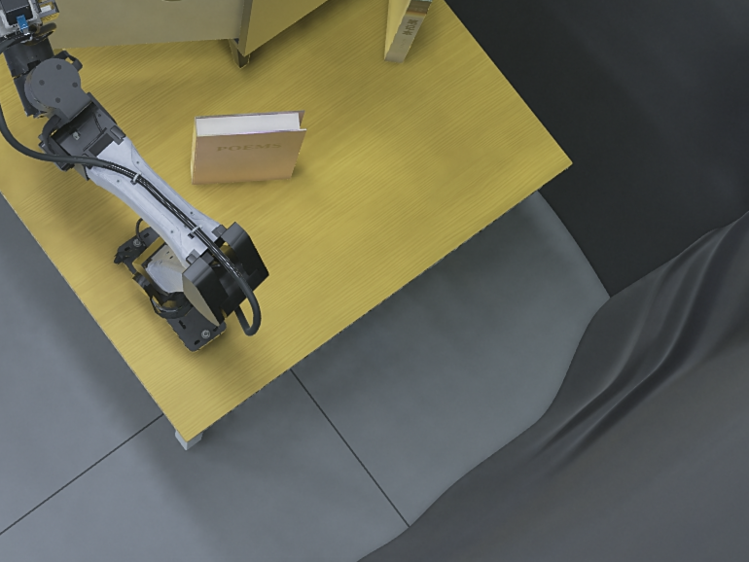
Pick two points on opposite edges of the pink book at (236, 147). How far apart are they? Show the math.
Actual span ≈ 16.1 cm
Opposite edges: (191, 150), (302, 144)
Span in the image = √((302 − 191)² + (150 − 144)²) = 111 px
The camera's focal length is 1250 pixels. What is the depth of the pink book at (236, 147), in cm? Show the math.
Depth = focal length × actual span ÷ span in the image = 1250 × 16.1 ÷ 111 = 181.3 cm
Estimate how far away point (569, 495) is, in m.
1.641
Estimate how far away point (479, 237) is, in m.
2.795
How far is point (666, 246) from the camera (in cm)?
251.8
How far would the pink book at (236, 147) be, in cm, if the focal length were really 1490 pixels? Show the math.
Depth = focal length × actual span ÷ span in the image = 1490 × 16.1 ÷ 111 = 216.1 cm
